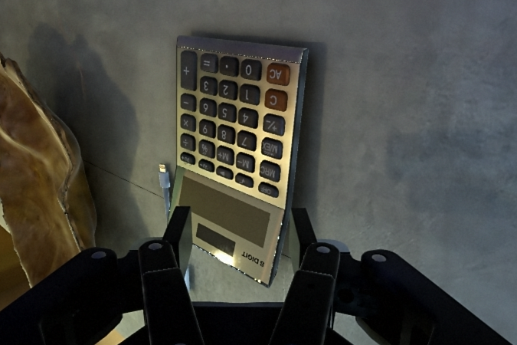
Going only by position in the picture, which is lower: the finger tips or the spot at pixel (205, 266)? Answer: In the picture, the spot at pixel (205, 266) appears lower than the finger tips.
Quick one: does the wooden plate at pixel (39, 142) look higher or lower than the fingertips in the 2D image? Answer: The wooden plate at pixel (39, 142) is higher in the 2D image.
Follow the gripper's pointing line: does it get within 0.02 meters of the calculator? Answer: yes
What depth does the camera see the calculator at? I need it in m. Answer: That's 0.253 meters.
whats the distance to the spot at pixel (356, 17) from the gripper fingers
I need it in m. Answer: roughly 0.113 meters
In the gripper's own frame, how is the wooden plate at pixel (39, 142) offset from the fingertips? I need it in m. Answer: It's 0.228 meters left, 0.025 meters down and 0.260 meters forward in the gripper's frame.
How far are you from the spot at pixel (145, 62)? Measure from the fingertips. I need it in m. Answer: My estimate: 0.175 meters.
